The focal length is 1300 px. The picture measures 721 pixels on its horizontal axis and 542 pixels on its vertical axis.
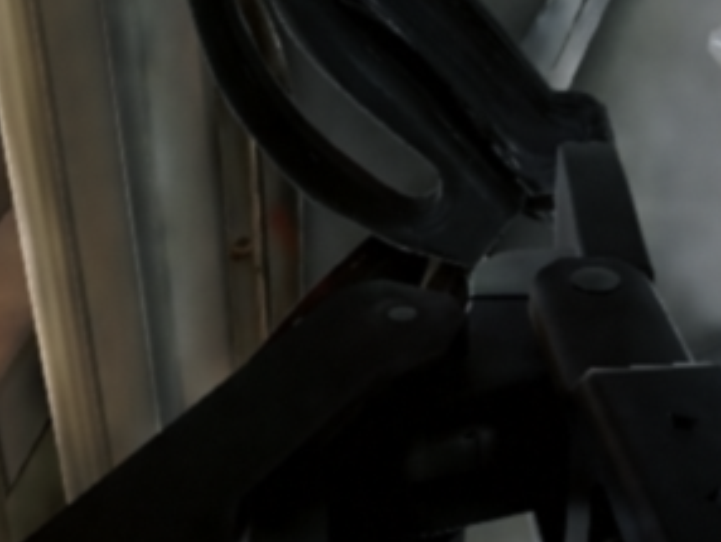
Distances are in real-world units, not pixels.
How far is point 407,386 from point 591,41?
26.2cm

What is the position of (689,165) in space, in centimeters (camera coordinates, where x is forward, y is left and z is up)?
(37.1, -9.6, 3.1)

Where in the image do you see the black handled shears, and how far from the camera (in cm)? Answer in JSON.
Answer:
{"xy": [467, 69], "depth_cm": 30.1}

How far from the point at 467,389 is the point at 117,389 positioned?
9.04 inches

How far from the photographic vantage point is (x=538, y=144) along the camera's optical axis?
309 mm

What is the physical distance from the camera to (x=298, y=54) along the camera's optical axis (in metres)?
0.368

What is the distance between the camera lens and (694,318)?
39.5 centimetres

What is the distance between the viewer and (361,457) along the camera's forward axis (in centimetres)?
12.3

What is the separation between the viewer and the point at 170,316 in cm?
36.0

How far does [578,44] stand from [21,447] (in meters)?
0.195

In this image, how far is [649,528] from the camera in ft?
0.282

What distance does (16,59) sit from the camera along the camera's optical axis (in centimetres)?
28.4

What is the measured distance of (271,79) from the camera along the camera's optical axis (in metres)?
0.326

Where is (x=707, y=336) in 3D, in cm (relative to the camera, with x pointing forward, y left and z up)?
(39.8, -10.7, -2.1)
